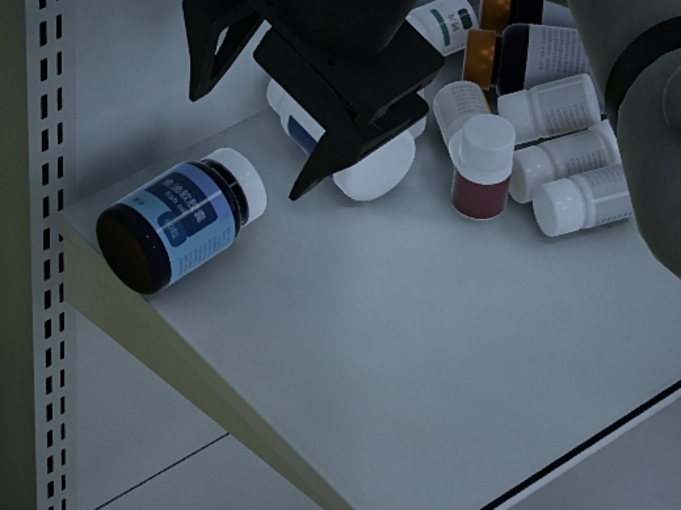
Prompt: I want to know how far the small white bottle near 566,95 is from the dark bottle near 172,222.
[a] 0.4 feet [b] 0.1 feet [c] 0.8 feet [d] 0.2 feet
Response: c

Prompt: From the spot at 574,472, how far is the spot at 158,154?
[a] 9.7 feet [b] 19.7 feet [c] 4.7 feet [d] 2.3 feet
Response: d

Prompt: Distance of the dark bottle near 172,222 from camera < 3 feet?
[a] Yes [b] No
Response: b

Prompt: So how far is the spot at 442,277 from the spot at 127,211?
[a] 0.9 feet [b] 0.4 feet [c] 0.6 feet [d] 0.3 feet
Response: c

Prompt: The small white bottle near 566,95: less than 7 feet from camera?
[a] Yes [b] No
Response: a

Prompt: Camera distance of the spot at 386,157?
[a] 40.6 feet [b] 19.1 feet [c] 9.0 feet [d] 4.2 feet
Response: d

